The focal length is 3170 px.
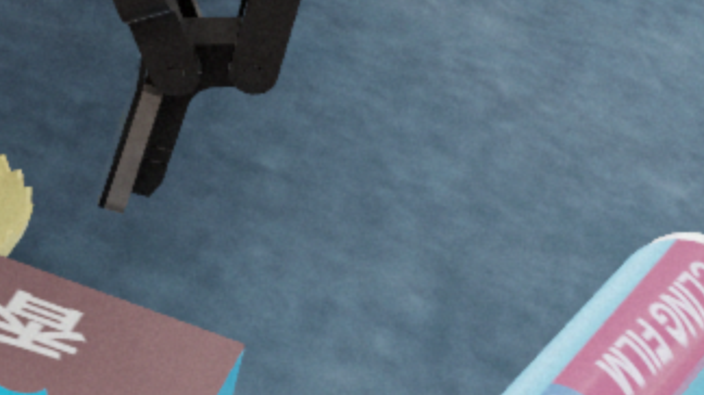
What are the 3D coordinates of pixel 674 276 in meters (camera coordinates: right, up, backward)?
(0.085, -0.021, -0.836)

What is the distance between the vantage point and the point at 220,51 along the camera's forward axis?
77.0 centimetres

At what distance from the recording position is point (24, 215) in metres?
0.81

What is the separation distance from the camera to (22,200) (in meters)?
0.81

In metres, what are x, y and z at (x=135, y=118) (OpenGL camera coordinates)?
(-0.053, 0.019, -0.776)

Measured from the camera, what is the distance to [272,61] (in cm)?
76.6

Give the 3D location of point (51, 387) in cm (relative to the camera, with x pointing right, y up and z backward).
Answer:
(-6.6, -4.2, -70.0)

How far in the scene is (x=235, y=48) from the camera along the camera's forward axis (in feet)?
2.51

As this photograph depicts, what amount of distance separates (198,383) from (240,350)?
1.9 centimetres

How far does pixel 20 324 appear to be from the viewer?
28.19 inches

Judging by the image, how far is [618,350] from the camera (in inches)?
31.34

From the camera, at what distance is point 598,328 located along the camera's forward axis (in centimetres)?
80.7

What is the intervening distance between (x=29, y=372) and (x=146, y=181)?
100mm

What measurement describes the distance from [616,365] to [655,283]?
0.05 m

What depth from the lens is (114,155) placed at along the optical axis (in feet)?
2.57
